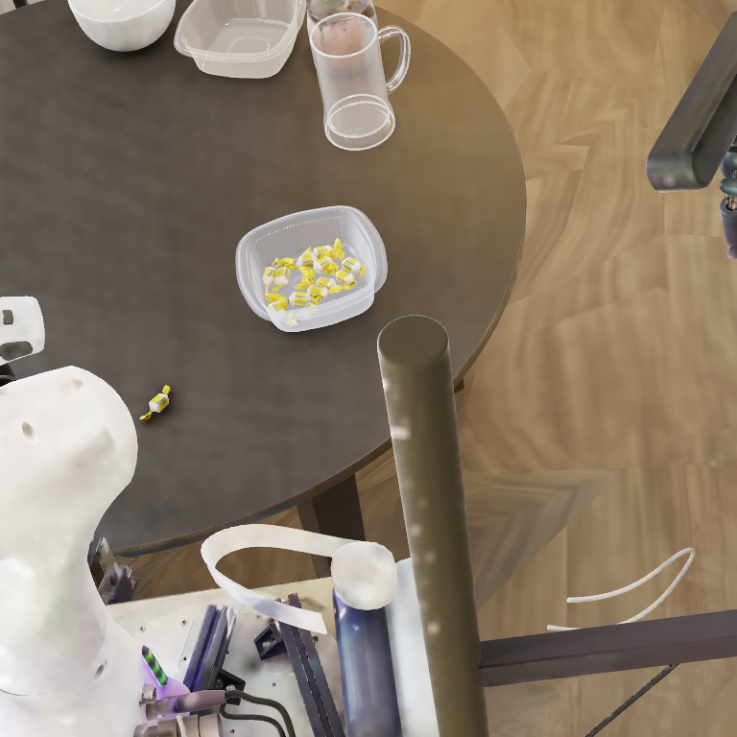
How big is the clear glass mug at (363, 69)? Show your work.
Physical size ≈ 17.4 cm
Edge pixels: (354, 12), (377, 145)
Size in the image = √((377 − 354)² + (145 − 12)²) = 135 px
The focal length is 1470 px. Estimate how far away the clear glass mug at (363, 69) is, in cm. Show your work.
Distance from the camera = focal length × physical size ÷ size in the image = 1470 × 17.4 ÷ 135 = 189.5 cm
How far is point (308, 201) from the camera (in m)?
1.887
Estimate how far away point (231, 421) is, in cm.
166.1
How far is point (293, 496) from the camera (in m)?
1.583
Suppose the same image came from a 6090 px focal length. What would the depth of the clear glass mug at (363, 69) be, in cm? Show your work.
Distance from the camera = focal length × physical size ÷ size in the image = 6090 × 17.4 ÷ 135 = 784.9 cm
